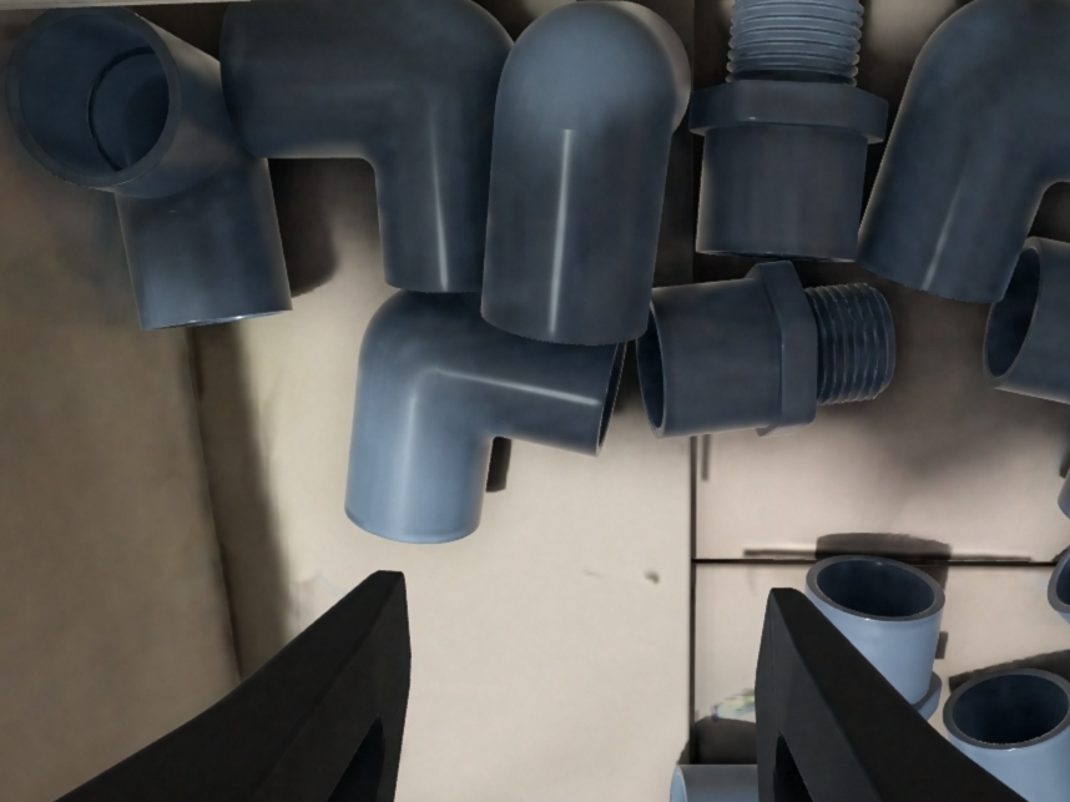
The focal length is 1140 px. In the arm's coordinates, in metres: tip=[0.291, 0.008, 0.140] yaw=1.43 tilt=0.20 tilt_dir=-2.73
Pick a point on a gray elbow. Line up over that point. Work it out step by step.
Gray elbow: at (177, 165)
Spot straight below the gripper: (658, 333)
Error right in the picture ≈ -0.071 m
Error up in the picture ≈ 0.031 m
Picture right, in the arm's axes = (cos(yaw), sin(yaw)) = (cos(1.43), sin(1.43)) = (0.140, 0.990)
Picture up, in the arm's axes = (-sin(yaw), cos(yaw)) = (-0.990, 0.140)
Move = error right · picture right + error up · picture up = -0.071 · (0.140, 0.990) + 0.031 · (-0.990, 0.140) = (-0.041, -0.066) m
Target = tip + move = (0.291, 0.008) + (-0.041, -0.066) = (0.250, -0.058) m
Distance to move = √((-0.041)² + (-0.066)²) = 0.078 m
Already lined up (within 0.02 m)? 0.078 ≥ 0.02, so no
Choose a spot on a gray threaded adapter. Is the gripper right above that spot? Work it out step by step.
Gray threaded adapter: at (803, 81)
Spot straight below the gripper: (658, 333)
Error right in the picture ≈ 0.021 m
Error up in the picture ≈ 0.045 m
Picture right, in the arm's axes = (cos(yaw), sin(yaw)) = (cos(1.43), sin(1.43)) = (0.140, 0.990)
Picture up, in the arm's axes = (-sin(yaw), cos(yaw)) = (-0.990, 0.140)
Move = error right · picture right + error up · picture up = 0.021 · (0.140, 0.990) + 0.045 · (-0.990, 0.140) = (-0.042, 0.027) m
Target = tip + move = (0.291, 0.008) + (-0.042, 0.027) = (0.249, 0.035) m
Distance to move = √((-0.042)² + 0.027²) = 0.050 m
Lined up (within 0.02 m)? 0.050 ≥ 0.02, so no
